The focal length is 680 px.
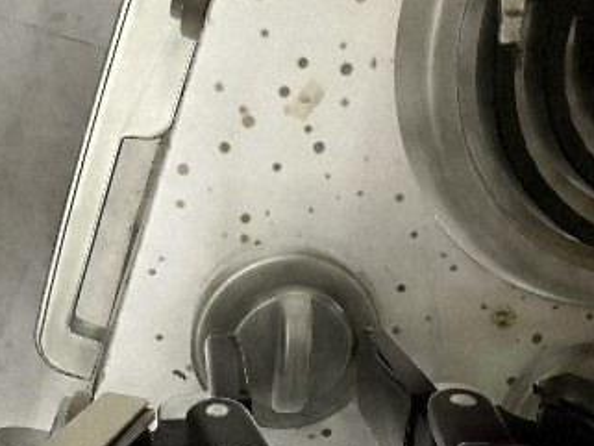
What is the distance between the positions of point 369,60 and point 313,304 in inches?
2.47

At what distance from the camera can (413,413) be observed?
0.454 ft

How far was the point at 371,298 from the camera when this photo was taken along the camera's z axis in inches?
7.39

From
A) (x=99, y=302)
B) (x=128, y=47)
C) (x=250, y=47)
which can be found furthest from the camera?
(x=99, y=302)

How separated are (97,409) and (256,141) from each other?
87 mm

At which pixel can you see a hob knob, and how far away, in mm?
(278, 332), 175 mm

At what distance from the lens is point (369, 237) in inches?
7.44

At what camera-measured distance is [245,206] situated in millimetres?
181

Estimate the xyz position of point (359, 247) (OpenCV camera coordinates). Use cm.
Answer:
(1.6, 0.7, 18.9)

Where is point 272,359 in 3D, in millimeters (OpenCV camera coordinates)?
(-7, 36, 179)

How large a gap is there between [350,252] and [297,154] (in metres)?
0.031

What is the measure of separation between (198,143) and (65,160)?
587 millimetres

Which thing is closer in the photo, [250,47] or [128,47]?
[250,47]

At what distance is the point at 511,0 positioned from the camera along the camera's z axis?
0.530ft

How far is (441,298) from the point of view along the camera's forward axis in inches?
7.74

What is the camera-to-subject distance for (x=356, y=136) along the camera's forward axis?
0.182 metres

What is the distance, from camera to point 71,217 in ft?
0.984

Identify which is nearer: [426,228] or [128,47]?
[426,228]
